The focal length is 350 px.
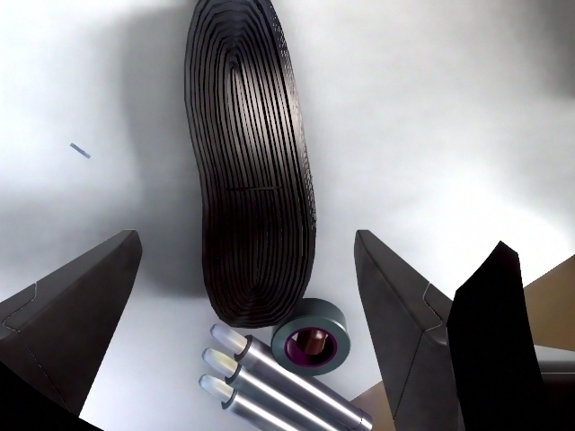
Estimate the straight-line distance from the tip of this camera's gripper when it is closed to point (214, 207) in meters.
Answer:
0.027

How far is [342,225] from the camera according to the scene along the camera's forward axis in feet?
0.589

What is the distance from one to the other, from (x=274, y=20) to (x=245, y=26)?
0.012 metres

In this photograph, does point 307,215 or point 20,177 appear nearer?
point 307,215

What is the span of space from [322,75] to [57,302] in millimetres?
126

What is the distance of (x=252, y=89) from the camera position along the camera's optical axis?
125 millimetres

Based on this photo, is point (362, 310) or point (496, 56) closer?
point (496, 56)

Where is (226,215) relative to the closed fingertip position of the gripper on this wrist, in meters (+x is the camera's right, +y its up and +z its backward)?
(-0.011, 0.009, -0.020)

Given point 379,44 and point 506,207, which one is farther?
point 506,207

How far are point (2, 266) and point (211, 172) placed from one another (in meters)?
0.144

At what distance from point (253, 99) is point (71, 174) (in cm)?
10.5

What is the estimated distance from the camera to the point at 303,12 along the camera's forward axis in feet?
0.463

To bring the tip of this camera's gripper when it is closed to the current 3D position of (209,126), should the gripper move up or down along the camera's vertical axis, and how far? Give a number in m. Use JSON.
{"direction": "up", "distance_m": 0.042}

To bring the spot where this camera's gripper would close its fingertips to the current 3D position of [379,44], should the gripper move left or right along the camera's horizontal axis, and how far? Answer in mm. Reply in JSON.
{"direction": "right", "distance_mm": 52}

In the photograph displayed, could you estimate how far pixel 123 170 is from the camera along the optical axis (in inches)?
6.64

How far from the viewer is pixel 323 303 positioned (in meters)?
0.195

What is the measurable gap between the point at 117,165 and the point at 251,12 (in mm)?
97

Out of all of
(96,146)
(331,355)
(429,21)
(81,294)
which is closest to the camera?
(81,294)

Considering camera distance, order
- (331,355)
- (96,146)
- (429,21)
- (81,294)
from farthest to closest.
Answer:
(331,355) > (96,146) > (429,21) > (81,294)

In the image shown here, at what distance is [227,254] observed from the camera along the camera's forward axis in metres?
0.151

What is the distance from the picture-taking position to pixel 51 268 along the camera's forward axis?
19.2 centimetres

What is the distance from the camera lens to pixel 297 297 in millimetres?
159

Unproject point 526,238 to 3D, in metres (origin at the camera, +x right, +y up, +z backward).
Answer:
(0.124, -0.012, -0.182)

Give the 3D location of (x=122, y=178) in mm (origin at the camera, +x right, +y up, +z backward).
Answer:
(-80, 18, -170)

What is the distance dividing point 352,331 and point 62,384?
155 mm

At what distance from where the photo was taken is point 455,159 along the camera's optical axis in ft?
0.542

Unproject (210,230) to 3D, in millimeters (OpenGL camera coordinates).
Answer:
(-32, -6, -146)
